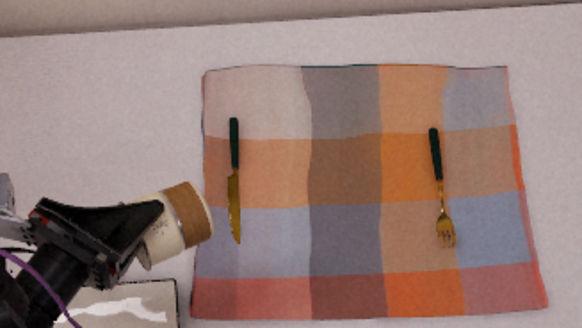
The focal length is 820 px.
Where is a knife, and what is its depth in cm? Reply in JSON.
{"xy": [234, 221], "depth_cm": 117.8}
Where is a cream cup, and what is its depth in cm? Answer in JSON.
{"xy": [169, 229], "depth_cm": 84.2}
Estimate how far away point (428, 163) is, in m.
1.20
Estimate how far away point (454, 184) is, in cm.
119.0
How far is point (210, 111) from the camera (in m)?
1.24
